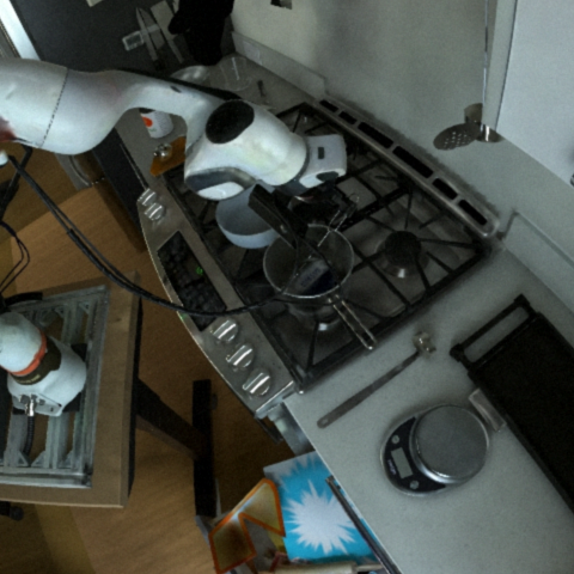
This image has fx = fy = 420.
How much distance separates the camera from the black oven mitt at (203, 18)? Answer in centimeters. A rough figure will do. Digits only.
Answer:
87
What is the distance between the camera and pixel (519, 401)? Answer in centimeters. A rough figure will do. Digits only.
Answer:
69
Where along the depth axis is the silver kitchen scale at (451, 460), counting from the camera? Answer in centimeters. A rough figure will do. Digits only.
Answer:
65
